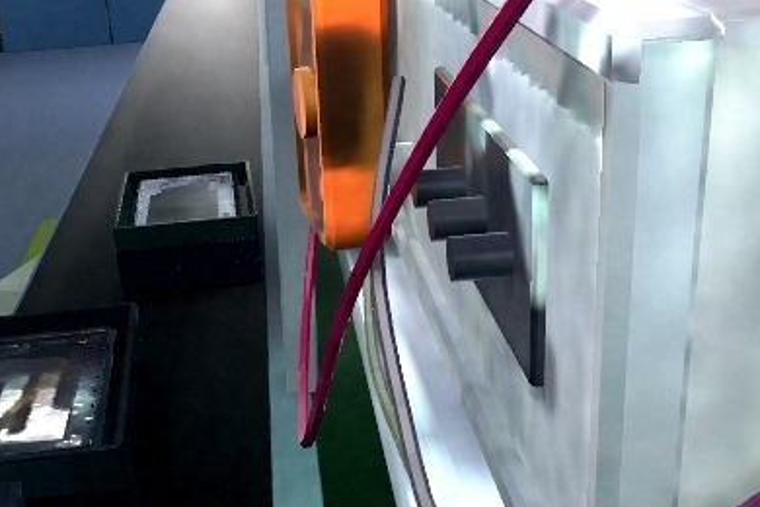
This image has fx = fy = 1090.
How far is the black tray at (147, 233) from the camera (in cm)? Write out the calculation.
Actual span ≈ 22.0 cm
Opposite edges: (115, 212), (254, 198)
Span in pixels = √((254 − 115)² + (212 − 198)²) = 140 px
Distance from the camera = focal length × actual span / span in pixels = 1090 × 22.0 / 140 = 171.3 cm
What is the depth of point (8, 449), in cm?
93.9
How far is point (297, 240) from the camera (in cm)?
129.1
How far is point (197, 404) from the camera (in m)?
1.374
